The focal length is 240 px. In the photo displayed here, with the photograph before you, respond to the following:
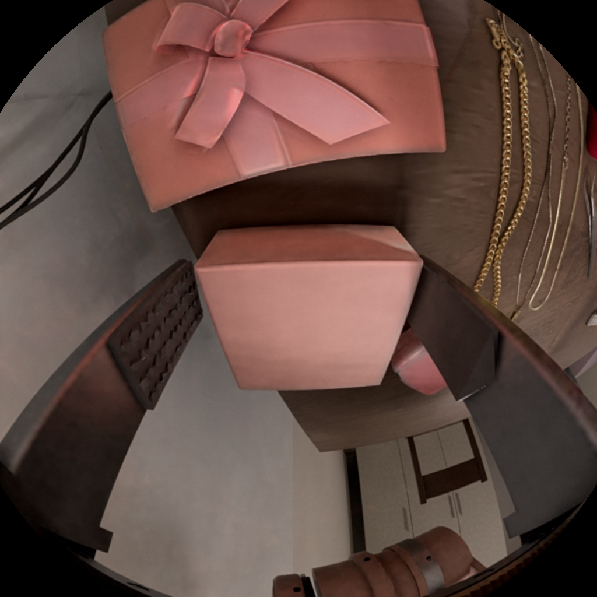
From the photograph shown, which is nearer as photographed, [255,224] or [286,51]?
[286,51]

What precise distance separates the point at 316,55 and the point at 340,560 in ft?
6.79

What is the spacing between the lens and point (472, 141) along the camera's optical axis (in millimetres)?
67

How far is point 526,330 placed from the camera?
14.1cm

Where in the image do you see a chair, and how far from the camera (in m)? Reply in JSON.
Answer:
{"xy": [460, 478], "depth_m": 0.790}

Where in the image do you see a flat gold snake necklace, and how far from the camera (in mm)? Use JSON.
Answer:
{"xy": [545, 268], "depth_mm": 101}

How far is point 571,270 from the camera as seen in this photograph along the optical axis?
102 mm

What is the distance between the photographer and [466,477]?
78.4cm

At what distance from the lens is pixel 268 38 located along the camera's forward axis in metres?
0.03

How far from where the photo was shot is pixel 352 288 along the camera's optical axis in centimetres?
7.7

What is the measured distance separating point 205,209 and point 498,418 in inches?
4.59

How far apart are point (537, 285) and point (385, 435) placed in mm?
235

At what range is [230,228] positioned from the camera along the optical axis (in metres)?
0.09

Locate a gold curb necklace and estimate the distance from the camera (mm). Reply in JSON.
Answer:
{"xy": [509, 124], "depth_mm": 56}

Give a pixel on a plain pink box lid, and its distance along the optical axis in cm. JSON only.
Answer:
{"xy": [274, 313], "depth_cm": 8.3}

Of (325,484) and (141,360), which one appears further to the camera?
(325,484)

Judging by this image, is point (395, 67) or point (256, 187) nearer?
point (395, 67)

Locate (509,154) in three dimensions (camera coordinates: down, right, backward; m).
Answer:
(-0.064, 0.093, -0.064)

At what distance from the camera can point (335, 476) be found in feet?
4.90

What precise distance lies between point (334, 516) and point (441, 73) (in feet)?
6.05

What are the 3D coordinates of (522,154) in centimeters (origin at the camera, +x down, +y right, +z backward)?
(-6.8, 10.6, -6.4)
